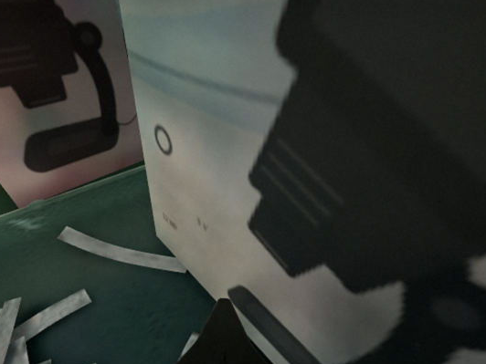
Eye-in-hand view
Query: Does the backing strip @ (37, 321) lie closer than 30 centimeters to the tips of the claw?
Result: yes
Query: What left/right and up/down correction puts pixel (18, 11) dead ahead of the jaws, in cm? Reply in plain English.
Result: Roughly 11.1 centimeters left and 12.1 centimeters up.
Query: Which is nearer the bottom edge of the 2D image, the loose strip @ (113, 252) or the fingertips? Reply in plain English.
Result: The fingertips are closer to the bottom edge than the loose strip @ (113, 252).
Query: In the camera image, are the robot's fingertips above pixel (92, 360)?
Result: Yes.
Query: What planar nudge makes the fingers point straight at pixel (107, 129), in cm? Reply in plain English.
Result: Jog 9.4 centimeters left and 5.6 centimeters up.
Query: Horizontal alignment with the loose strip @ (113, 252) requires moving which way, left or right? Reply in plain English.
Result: left
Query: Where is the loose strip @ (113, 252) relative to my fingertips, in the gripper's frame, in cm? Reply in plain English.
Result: Shift 7.3 centimeters left, 1.3 centimeters down and 6.1 centimeters forward.
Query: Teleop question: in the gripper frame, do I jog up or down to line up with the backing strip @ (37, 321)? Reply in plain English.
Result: For pointing at the backing strip @ (37, 321), the required vertical shift in the gripper's own frame is down.
